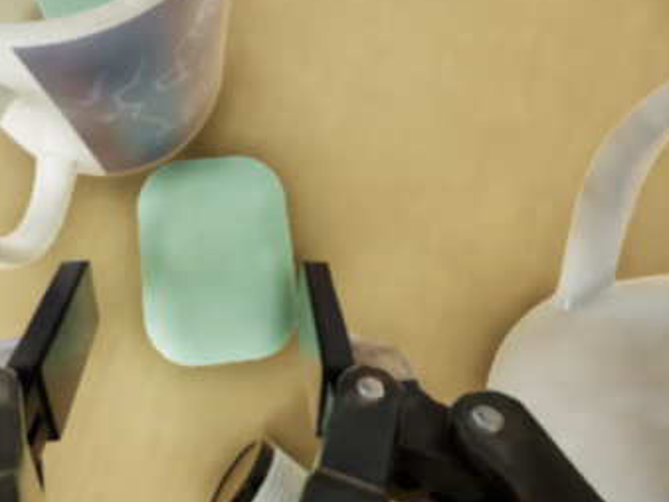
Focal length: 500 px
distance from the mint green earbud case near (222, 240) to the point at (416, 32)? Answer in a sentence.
That's roughly 4.3 inches.

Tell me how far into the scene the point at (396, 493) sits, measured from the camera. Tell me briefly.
4.0 inches.

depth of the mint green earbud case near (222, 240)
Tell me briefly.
Somewhere near 5.4 inches.

